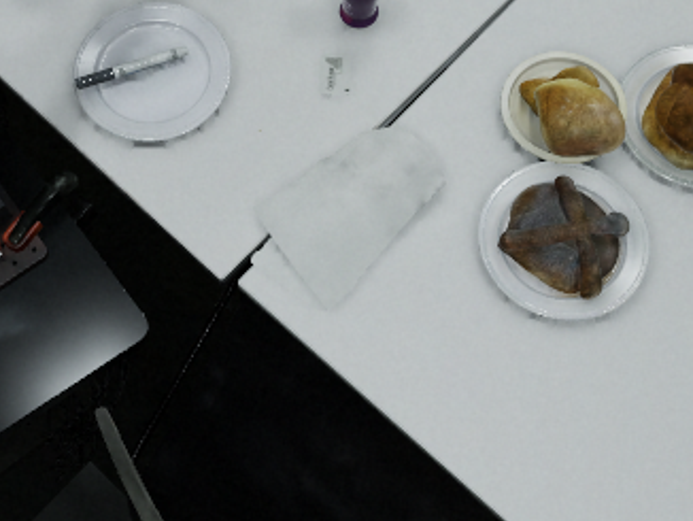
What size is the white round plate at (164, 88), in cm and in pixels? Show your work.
Actual size ~ 18.9 cm
Endpoints: (72, 71), (231, 71)
Size in the image = 231 - 72 = 159 px
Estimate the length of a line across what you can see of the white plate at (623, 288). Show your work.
Actual size ~ 19.1 cm
Endpoints: (478, 241), (650, 241)
Size in the image = 650 - 478 = 172 px
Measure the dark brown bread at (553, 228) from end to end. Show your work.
Actual size ~ 12.8 cm
Endpoints: (514, 201), (612, 268)
Size in the image = sqrt((612 - 514)**2 + (268 - 201)**2) = 119 px
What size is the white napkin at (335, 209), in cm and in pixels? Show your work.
Actual size ~ 23.1 cm
Endpoints: (274, 279), (406, 131)
Size in the image = sqrt((406 - 274)**2 + (279 - 131)**2) = 198 px
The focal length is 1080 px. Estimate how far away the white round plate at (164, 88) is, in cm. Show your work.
Distance = focal length * actual size / size in the image = 1080 * 18.9 / 159 = 128.4 cm
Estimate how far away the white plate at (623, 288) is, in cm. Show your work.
Distance = focal length * actual size / size in the image = 1080 * 19.1 / 172 = 119.9 cm
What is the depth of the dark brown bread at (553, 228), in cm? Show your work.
Distance = focal length * actual size / size in the image = 1080 * 12.8 / 119 = 116.2 cm
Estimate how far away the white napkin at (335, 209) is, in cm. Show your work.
Distance = focal length * actual size / size in the image = 1080 * 23.1 / 198 = 126.0 cm
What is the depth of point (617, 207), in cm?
121.1
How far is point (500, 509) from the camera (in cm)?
109.6
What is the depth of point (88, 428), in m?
1.318
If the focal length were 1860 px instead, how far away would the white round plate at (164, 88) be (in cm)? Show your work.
Distance = focal length * actual size / size in the image = 1860 * 18.9 / 159 = 221.1 cm
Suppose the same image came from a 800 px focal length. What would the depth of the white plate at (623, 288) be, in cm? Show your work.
Distance = focal length * actual size / size in the image = 800 * 19.1 / 172 = 88.8 cm
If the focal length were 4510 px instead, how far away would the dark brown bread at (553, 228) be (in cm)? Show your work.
Distance = focal length * actual size / size in the image = 4510 * 12.8 / 119 = 485.1 cm
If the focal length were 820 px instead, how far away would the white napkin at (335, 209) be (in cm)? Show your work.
Distance = focal length * actual size / size in the image = 820 * 23.1 / 198 = 95.7 cm
